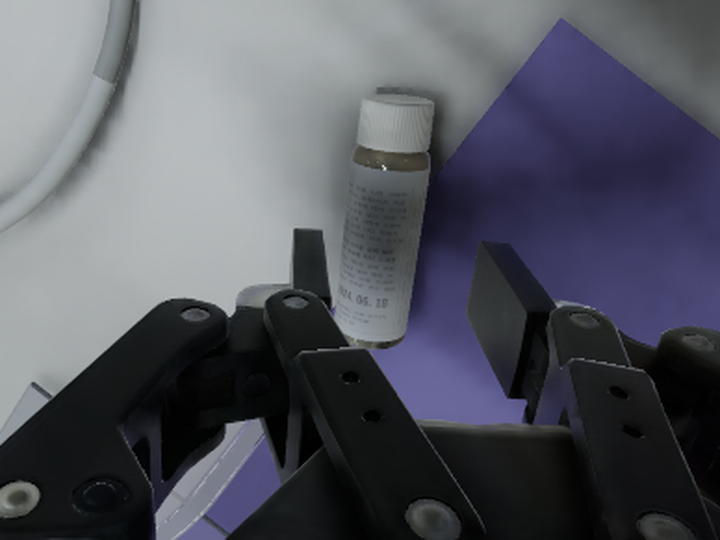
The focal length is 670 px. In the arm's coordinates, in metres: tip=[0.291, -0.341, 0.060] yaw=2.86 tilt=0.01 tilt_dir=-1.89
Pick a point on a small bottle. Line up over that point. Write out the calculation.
Small bottle: pixel (381, 173)
Where the gripper would land: (379, 225)
Error right in the picture ≈ -0.001 m
Error up in the picture ≈ 0.016 m
Picture right, in the arm's axes = (cos(yaw), sin(yaw)) = (cos(2.86), sin(2.86)) = (-0.961, 0.278)
Picture up, in the arm's axes = (-sin(yaw), cos(yaw)) = (-0.278, -0.961)
Move = error right * picture right + error up * picture up = -0.001 * (-0.961, 0.278) + 0.016 * (-0.278, -0.961) = (-0.003, -0.016) m
Goal = tip + move = (0.291, -0.341) + (-0.003, -0.016) = (0.288, -0.357) m
Distance to move = sqrt((-0.003)^2 + (-0.016)^2) = 0.016 m
Lined up to begin with (within 0.02 m)? 0.016 < 0.02, so yes
